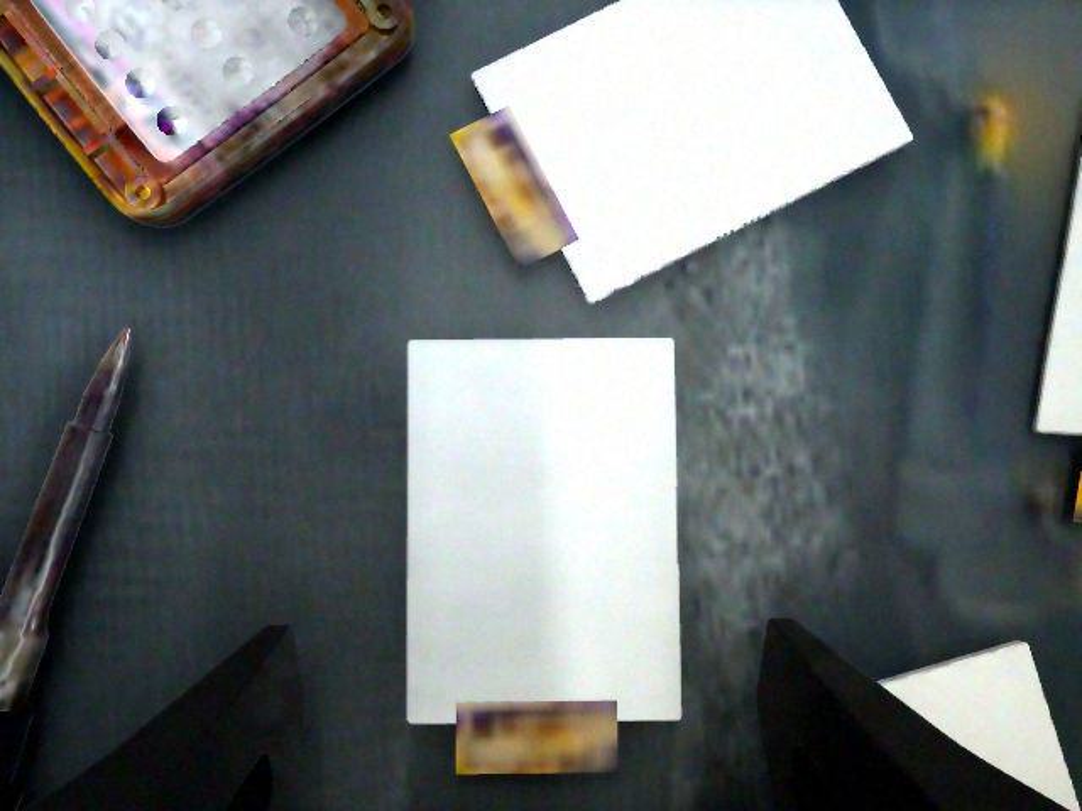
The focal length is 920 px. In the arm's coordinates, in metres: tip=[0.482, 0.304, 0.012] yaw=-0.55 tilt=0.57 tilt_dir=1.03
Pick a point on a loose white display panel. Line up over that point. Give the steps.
Loose white display panel: at (643, 107)
Spot straight below the gripper: (530, 625)
Error right in the picture ~ 0.019 m
Error up in the picture ~ 0.081 m
Picture right, in the arm's axes = (cos(yaw), sin(yaw)) = (cos(-0.55), sin(-0.55)) = (0.853, -0.523)
Picture up, in the arm's axes = (-sin(yaw), cos(yaw)) = (0.523, 0.853)
Move = error right * picture right + error up * picture up = 0.019 * (0.853, -0.523) + 0.081 * (0.523, 0.853) = (0.059, 0.059) m
New position = tip + move = (0.482, 0.304) + (0.059, 0.059) = (0.541, 0.363) m
Distance to move = sqrt(0.059**2 + 0.059**2) = 0.083 m
Already lined up (within 0.02 m)? 0.083 >= 0.02, so no
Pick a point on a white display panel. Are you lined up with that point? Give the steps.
White display panel: at (580, 531)
Spot straight below the gripper: (530, 625)
Error right in the picture ~ 0.008 m
Error up in the picture ~ 0.014 m
Picture right, in the arm's axes = (cos(yaw), sin(yaw)) = (cos(-0.55), sin(-0.55)) = (0.853, -0.523)
Picture up, in the arm's axes = (-sin(yaw), cos(yaw)) = (0.523, 0.853)
Move = error right * picture right + error up * picture up = 0.008 * (0.853, -0.523) + 0.014 * (0.523, 0.853) = (0.014, 0.008) m
New position = tip + move = (0.482, 0.304) + (0.014, 0.008) = (0.496, 0.312) m
Distance to move = sqrt(0.014**2 + 0.008**2) = 0.016 m
Lined up (within 0.02 m)? 0.016 < 0.02, so yes
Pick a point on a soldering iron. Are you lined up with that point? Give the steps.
Soldering iron: at (24, 624)
Spot straight below the gripper: (530, 625)
Error right in the picture ~ -0.072 m
Error up in the picture ~ 0.002 m
Picture right, in the arm's axes = (cos(yaw), sin(yaw)) = (cos(-0.55), sin(-0.55)) = (0.853, -0.523)
Picture up, in the arm's axes = (-sin(yaw), cos(yaw)) = (0.523, 0.853)
Move = error right * picture right + error up * picture up = -0.072 * (0.853, -0.523) + 0.002 * (0.523, 0.853) = (-0.060, 0.039) m
New position = tip + move = (0.482, 0.304) + (-0.060, 0.039) = (0.422, 0.343) m
Distance to move = sqrt((-0.060)**2 + 0.039**2) = 0.072 m
Lined up (within 0.02 m)? 0.072 >= 0.02, so no
